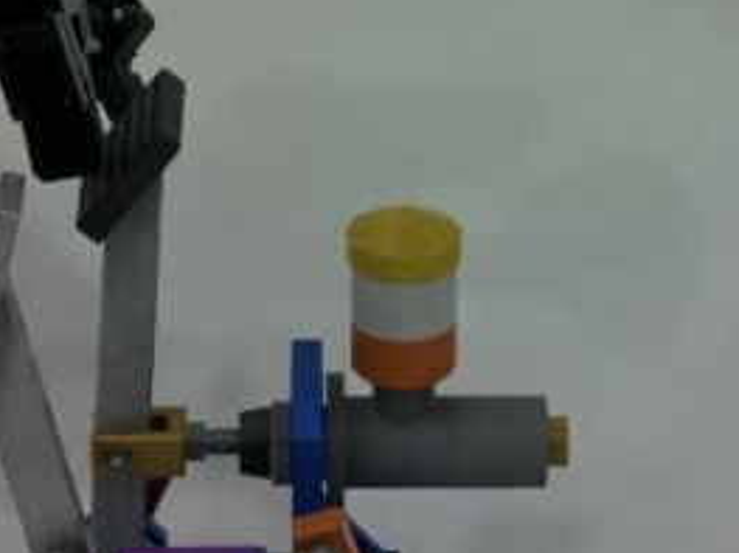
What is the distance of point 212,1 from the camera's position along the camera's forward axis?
5.542 ft

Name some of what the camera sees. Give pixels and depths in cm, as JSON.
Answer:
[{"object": "yellow white orange cylinder", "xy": [386, 242], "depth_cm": 118.8}, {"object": "forked rod", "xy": [150, 458], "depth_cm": 121.6}, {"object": "brake pedal", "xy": [110, 195], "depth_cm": 117.3}, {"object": "throttle pedal", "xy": [46, 492], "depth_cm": 116.4}]

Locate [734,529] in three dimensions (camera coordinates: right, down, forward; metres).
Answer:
(0.101, 0.070, 1.333)

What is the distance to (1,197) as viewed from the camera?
3.710ft

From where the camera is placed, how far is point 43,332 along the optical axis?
4.749 ft

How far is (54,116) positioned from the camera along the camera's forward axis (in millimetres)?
1179

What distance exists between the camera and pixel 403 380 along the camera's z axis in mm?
1201

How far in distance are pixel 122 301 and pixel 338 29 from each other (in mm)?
474

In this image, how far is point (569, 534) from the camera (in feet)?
4.364

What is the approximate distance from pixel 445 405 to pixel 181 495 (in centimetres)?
15.5

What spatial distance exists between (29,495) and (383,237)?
0.109 m

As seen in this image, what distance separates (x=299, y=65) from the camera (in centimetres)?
163.5

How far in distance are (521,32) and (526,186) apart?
131 millimetres

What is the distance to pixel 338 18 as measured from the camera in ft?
5.493

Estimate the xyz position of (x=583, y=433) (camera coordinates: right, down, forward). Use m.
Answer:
(0.062, 0.045, 1.386)
